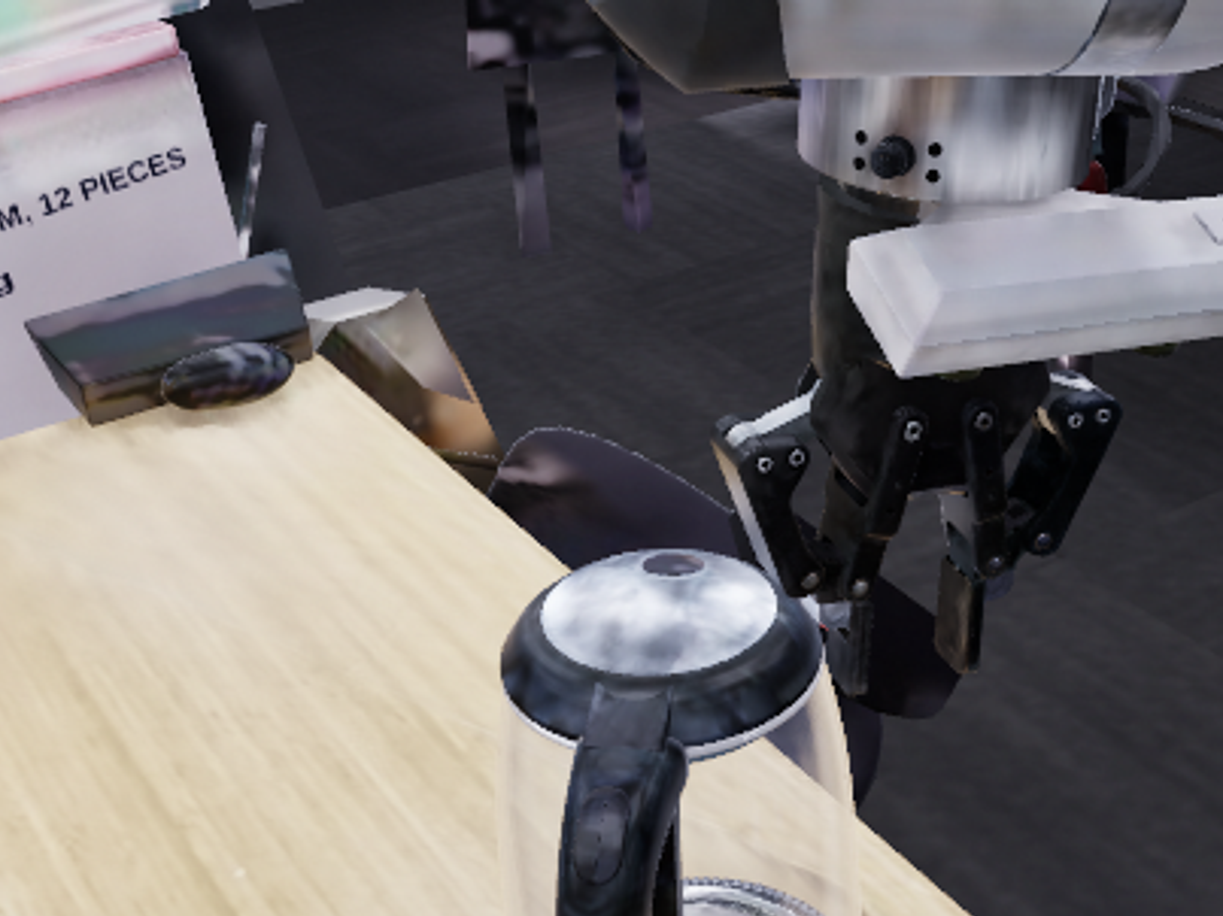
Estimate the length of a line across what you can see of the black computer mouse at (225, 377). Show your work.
Actual size ≈ 10.0 cm
Endpoints: (162, 394), (293, 361)
Size in pixels = sqrt((293 - 162)^2 + (394 - 361)^2) = 135 px
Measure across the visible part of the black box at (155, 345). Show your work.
Actual size ≈ 19.9 cm
Endpoints: (51, 375), (303, 303)
Size in pixels = sqrt((303 - 51)^2 + (375 - 303)^2) = 262 px
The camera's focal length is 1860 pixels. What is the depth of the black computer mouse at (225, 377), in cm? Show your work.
Depth = focal length * actual size / size in pixels = 1860 * 10.0 / 135 = 137.8 cm
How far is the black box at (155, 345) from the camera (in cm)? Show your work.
Depth = focal length * actual size / size in pixels = 1860 * 19.9 / 262 = 141.3 cm
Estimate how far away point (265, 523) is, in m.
1.269
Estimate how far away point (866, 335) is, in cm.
55.2
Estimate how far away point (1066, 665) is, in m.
2.381
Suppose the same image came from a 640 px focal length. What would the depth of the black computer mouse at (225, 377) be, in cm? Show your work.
Depth = focal length * actual size / size in pixels = 640 * 10.0 / 135 = 47.4 cm
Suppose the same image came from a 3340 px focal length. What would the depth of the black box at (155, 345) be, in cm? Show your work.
Depth = focal length * actual size / size in pixels = 3340 * 19.9 / 262 = 253.7 cm
